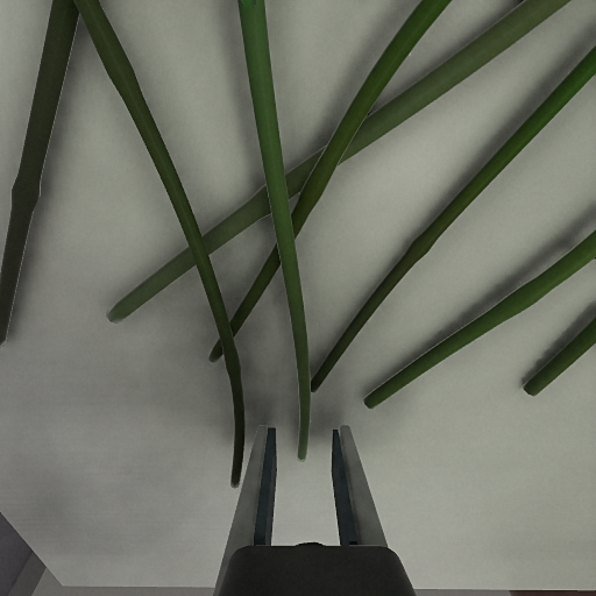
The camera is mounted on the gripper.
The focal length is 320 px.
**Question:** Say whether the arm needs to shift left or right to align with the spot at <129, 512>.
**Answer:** left

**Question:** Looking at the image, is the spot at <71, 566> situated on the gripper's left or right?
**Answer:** left

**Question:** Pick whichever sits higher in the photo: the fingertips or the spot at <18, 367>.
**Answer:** the spot at <18, 367>

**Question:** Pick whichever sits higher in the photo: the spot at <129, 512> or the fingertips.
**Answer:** the fingertips

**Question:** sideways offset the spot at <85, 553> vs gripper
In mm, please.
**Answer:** left: 136

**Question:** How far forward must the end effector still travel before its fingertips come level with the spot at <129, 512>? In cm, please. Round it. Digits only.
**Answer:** 3

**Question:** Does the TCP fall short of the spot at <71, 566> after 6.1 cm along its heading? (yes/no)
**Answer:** no

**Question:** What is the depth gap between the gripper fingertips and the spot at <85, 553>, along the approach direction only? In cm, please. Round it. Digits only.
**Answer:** 4

